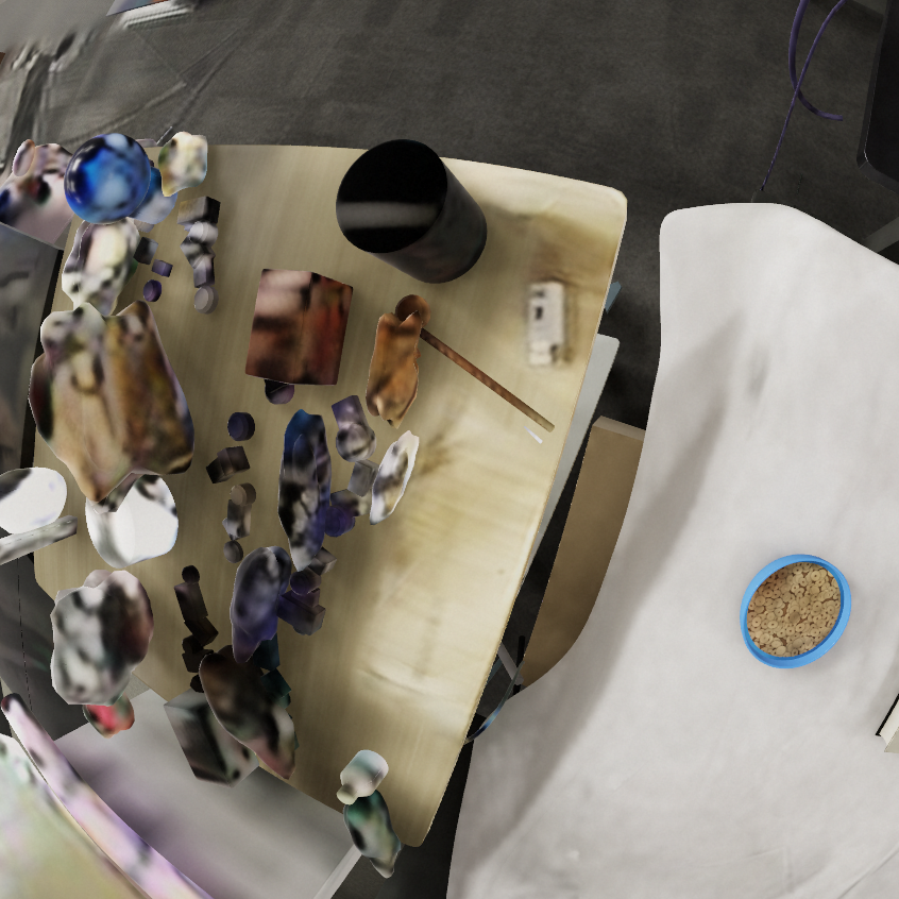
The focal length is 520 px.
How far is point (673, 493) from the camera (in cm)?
51.0
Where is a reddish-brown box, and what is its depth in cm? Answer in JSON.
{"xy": [312, 333], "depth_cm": 36.6}
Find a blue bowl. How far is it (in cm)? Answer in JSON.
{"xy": [783, 634], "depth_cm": 36.0}
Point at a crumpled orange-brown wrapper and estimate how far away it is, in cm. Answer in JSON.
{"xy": [384, 377], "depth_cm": 37.3}
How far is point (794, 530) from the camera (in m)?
0.379
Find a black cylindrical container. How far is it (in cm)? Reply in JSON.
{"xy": [439, 240], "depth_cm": 30.9}
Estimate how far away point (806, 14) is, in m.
0.902
